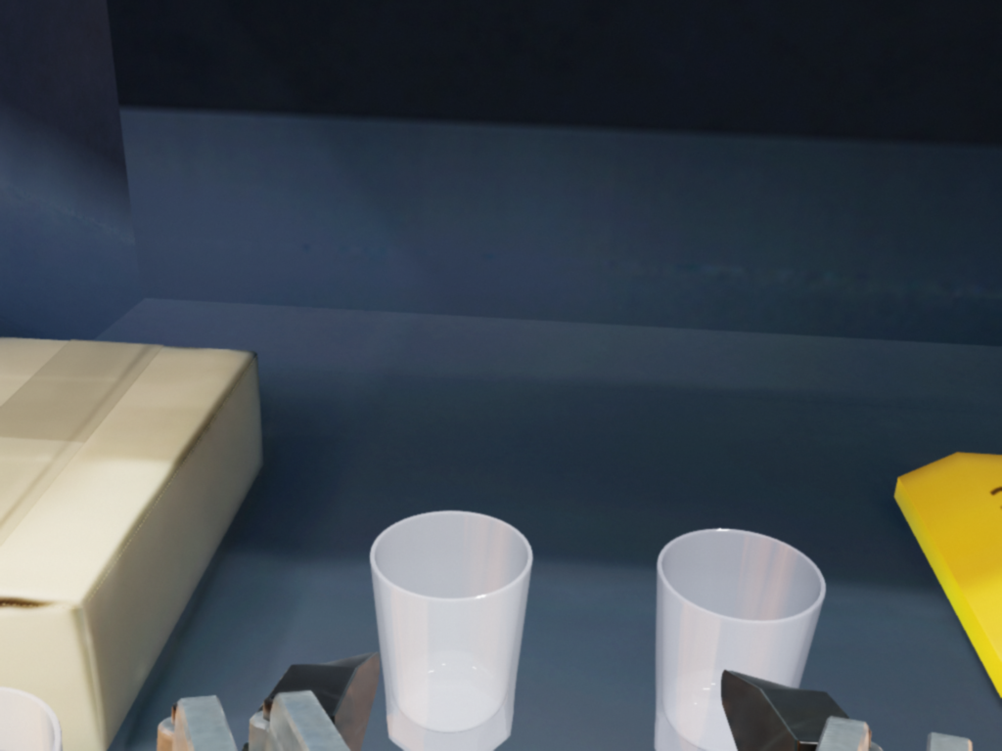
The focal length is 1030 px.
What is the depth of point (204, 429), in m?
0.420
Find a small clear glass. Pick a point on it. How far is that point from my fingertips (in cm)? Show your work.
Where the fingertips would meet: at (548, 667), depth: about 22.6 cm
Small clear glass: at (424, 622), depth: about 30.6 cm
Ahead = object depth - fingertip depth = 30.6 - 22.6 = 8.0 cm
Right of the fingertips: about -3.3 cm
Down from the fingertips: about 0.9 cm
Distance = sqrt(ahead^2 + right^2 + down^2) = sqrt(8.0^2 + (-3.3)^2 + 0.9^2) = 8.7 cm
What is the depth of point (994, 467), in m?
0.479
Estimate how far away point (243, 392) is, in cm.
47.2
